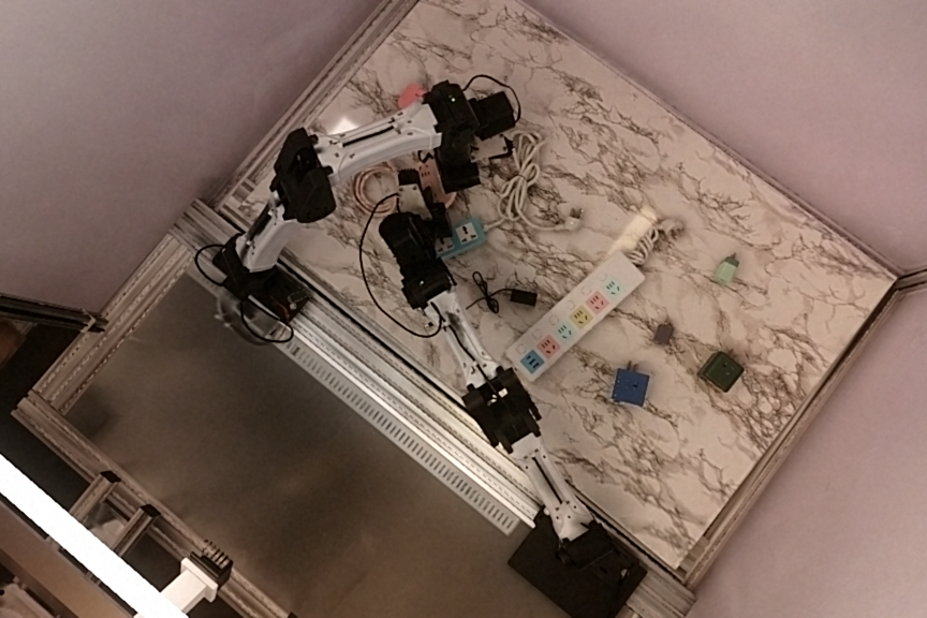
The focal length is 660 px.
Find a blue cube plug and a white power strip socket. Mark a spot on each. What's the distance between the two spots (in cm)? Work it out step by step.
Blue cube plug: at (634, 384), depth ≈ 120.5 cm
White power strip socket: at (580, 306), depth ≈ 125.7 cm
Difference across the image ≈ 17.0 cm
Depth difference = 125.7 - 120.5 = 5.2 cm
Total distance = √(difference across the image² + depth difference²) = √(17.0² + 5.2²) = 17.8 cm
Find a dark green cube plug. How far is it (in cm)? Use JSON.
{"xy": [722, 378], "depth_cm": 120.5}
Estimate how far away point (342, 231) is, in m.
1.320
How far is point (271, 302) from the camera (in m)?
1.291
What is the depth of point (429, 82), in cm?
136.0
